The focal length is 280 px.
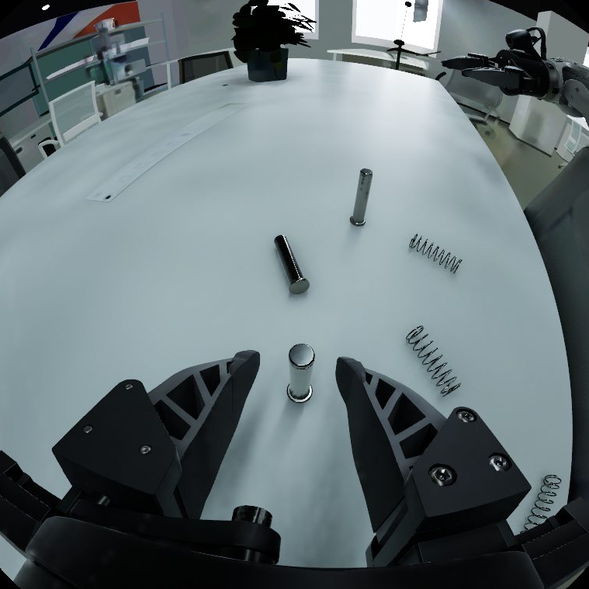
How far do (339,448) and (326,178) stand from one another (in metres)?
0.293

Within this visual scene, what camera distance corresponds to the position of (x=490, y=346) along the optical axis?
0.182 m

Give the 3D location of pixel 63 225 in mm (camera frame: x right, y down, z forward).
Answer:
(-327, -98, 285)

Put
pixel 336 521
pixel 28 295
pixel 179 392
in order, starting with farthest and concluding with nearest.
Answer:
pixel 28 295
pixel 336 521
pixel 179 392

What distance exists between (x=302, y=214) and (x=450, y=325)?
176 mm

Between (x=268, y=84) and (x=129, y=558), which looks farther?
(x=268, y=84)

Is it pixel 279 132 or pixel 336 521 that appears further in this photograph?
pixel 279 132

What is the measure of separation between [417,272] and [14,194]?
85.8cm

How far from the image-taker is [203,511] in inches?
4.70

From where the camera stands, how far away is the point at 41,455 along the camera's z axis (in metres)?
0.121

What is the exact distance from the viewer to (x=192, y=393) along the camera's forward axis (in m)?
0.082

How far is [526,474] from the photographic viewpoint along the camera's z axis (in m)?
0.117

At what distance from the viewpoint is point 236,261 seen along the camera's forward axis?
0.766 feet

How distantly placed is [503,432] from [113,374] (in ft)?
0.944

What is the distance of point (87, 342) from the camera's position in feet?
0.600

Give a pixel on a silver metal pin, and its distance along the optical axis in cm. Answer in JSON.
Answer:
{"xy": [302, 390], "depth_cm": 14.6}

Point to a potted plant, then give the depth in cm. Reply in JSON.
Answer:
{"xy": [265, 21], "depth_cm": 52.8}

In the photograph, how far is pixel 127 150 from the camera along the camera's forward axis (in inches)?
16.64

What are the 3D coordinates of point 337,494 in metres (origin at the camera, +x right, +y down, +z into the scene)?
(0.025, 0.114, 0.128)
